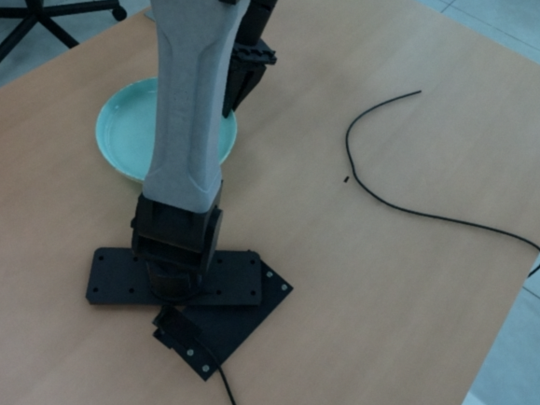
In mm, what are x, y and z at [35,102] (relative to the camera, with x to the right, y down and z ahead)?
(-350, -150, 701)

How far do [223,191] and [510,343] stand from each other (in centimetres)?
111.4

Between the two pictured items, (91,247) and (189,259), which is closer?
(189,259)

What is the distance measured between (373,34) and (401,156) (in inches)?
11.46

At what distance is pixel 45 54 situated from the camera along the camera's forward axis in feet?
5.861

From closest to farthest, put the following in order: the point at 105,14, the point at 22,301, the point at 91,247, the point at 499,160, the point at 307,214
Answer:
the point at 22,301, the point at 91,247, the point at 307,214, the point at 499,160, the point at 105,14

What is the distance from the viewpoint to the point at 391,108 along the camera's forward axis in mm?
786

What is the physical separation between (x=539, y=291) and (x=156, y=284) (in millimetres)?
1359

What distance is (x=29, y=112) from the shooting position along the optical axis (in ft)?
2.259

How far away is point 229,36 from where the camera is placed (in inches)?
13.95

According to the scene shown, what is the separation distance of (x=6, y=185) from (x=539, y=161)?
2.566ft

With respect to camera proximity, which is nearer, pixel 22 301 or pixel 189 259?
pixel 189 259

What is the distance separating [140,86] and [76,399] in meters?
0.405

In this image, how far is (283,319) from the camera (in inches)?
22.19

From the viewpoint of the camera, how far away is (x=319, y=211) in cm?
65.5

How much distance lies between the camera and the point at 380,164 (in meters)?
0.716

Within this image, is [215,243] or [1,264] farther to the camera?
[1,264]

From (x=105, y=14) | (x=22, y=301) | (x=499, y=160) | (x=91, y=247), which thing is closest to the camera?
(x=22, y=301)

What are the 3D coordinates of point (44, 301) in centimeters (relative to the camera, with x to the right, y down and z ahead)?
(-25.7, 11.3, 53.9)

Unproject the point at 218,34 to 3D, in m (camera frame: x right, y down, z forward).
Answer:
(-0.036, -0.119, 0.336)

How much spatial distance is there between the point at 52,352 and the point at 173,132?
292 mm

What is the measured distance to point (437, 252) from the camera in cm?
64.2

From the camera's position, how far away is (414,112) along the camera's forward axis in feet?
2.584
